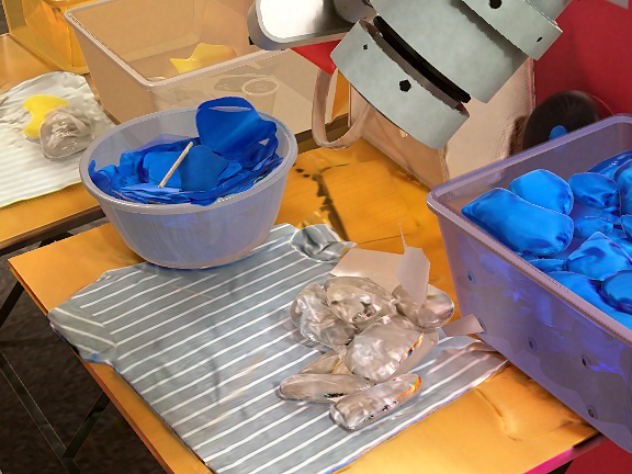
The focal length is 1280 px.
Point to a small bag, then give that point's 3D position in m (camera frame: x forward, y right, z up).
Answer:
(312,384), at (1.170, -0.003, -0.135)

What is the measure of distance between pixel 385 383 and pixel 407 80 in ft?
2.159

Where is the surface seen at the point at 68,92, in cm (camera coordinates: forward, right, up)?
(187.3, -35.9, 20.9)

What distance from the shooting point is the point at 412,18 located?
0.536 metres

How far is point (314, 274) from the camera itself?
135.4 cm

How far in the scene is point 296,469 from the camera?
3.629 feet

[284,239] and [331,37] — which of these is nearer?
[331,37]

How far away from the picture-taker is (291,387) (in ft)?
3.852

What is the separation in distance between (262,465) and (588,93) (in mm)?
555

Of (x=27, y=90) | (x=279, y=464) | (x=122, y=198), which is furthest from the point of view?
(x=27, y=90)

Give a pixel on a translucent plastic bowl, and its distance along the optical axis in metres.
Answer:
[142,227], 1.331 metres

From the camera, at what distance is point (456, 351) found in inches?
48.38

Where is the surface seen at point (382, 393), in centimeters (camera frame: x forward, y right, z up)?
(115.7, 6.0, -14.1)

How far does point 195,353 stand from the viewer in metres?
1.253

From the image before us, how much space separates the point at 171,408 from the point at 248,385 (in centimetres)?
7.5

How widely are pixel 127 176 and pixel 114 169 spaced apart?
16 mm

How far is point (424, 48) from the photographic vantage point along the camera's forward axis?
53.5 centimetres

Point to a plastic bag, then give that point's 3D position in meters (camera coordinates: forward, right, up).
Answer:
(56, 139), at (1.703, -0.342, 0.128)

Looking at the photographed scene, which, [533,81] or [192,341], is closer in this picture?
[192,341]

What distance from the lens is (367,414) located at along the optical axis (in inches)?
44.91
